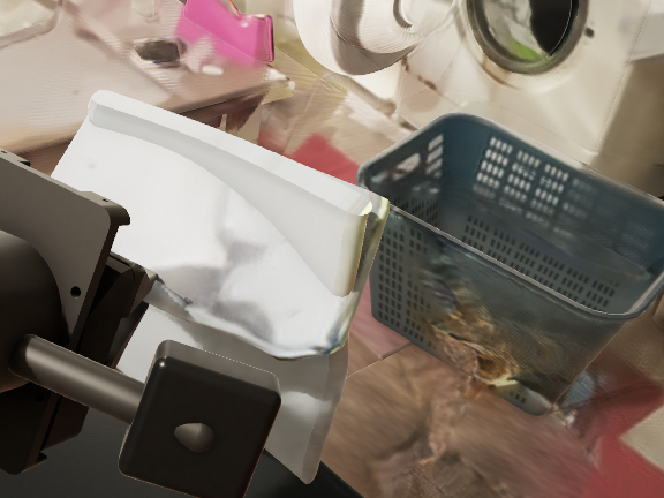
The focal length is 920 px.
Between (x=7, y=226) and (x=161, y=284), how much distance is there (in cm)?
9.4

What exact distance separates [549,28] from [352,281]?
1.673 m

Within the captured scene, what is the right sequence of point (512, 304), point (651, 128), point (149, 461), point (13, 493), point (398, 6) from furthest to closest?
point (651, 128), point (398, 6), point (512, 304), point (13, 493), point (149, 461)

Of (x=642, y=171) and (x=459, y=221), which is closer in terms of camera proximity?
(x=459, y=221)

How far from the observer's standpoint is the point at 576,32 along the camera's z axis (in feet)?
6.220

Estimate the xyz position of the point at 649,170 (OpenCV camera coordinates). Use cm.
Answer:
(73.6, -18.3, 215.3)

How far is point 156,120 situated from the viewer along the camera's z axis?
17.10 inches

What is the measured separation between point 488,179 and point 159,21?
73.8cm

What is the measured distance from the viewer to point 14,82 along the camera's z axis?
156.7 centimetres

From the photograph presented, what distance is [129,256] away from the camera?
41.9 cm

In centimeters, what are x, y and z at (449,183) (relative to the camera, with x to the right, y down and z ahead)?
(24.4, -13.6, 193.1)

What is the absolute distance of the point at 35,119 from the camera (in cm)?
148.5

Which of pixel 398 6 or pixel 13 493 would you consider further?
pixel 398 6

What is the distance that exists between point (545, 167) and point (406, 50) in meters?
0.497

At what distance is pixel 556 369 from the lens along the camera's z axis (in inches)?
61.46

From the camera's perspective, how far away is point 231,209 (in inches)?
16.53

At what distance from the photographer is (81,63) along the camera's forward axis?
65.16 inches
